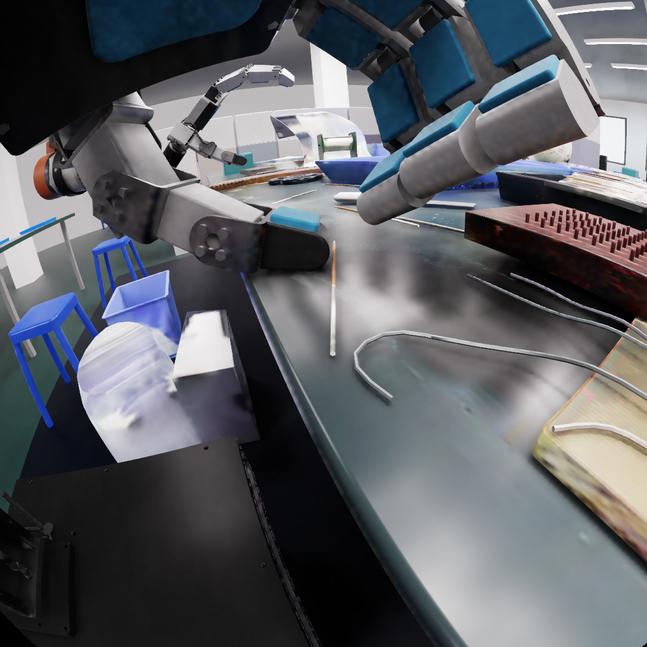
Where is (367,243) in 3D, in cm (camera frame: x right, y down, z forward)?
(2.1, -3.8, 14.4)

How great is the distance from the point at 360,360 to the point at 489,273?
6.7cm

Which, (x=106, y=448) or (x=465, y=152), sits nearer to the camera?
(x=465, y=152)

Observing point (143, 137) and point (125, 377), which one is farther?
point (125, 377)

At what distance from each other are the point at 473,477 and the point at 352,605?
765 mm

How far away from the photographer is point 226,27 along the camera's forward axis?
69 millimetres

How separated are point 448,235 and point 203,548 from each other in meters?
0.488

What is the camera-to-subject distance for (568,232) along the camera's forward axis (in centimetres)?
8.4

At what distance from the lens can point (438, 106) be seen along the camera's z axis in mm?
89

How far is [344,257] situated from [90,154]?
116 millimetres

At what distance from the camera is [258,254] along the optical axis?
0.361ft

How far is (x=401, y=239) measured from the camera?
14.6 cm

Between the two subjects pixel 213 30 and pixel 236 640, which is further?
pixel 236 640

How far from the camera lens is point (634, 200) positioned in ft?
0.546

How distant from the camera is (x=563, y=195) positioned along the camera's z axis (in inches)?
6.75

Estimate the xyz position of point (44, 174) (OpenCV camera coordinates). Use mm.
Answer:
(-477, -238, 341)

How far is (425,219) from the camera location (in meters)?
0.179
